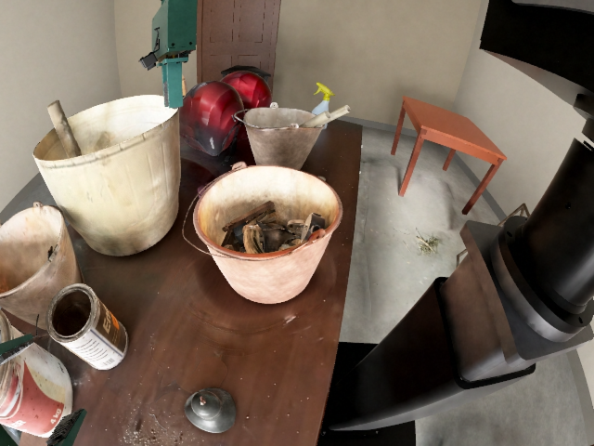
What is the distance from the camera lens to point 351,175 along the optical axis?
34.60 inches

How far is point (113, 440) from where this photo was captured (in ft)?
0.781

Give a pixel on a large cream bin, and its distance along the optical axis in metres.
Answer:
(135, 209), 0.432 metres

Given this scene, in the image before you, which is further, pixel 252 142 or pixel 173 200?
pixel 252 142

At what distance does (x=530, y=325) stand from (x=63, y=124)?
83.5 centimetres

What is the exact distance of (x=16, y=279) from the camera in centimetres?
32.9

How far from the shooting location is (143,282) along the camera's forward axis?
0.480m

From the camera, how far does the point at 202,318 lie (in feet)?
1.463

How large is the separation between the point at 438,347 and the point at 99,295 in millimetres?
613

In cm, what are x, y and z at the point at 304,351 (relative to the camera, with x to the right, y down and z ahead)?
(1.4, 22.8, 42.3)

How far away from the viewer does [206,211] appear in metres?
0.441

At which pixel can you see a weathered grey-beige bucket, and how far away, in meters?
(267, 125), 0.861 meters

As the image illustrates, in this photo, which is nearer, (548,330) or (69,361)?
(548,330)

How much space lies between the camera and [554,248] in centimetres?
12.3

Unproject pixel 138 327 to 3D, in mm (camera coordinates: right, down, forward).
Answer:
(-302, 199, 405)

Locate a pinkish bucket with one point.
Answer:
[259,187]

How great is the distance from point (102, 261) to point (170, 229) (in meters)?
0.196

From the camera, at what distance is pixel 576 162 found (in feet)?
0.338

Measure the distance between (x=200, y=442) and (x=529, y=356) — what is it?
1.408ft

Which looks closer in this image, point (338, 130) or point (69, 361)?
point (69, 361)
